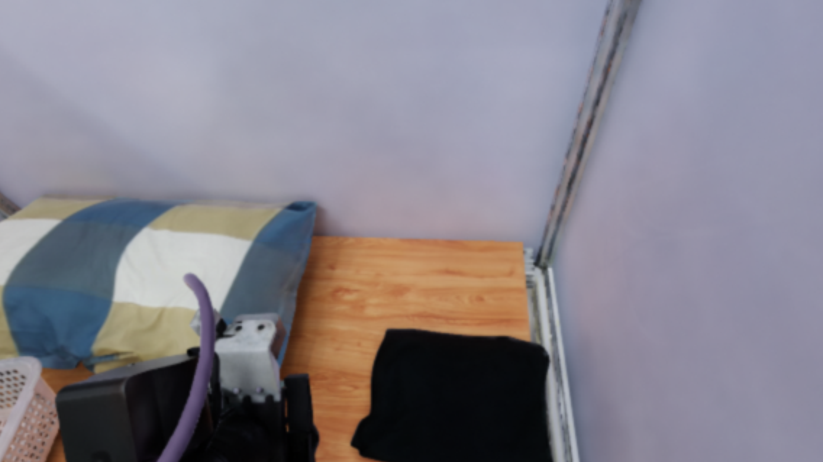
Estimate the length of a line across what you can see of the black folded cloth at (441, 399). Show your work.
Actual span: about 27.7 cm
Edges: (371, 392), (546, 410)
Span in pixels = sqrt((546 - 371)^2 + (410 - 392)^2) = 176 px
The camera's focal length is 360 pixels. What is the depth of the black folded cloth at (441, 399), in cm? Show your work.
Distance from the camera = focal length * actual span / span in pixels = 360 * 27.7 / 176 = 56.7 cm
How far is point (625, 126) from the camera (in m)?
0.45
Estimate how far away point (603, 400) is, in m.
0.48
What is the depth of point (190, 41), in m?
0.52
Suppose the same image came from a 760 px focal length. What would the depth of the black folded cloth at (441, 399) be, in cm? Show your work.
Distance from the camera = focal length * actual span / span in pixels = 760 * 27.7 / 176 = 119.6 cm
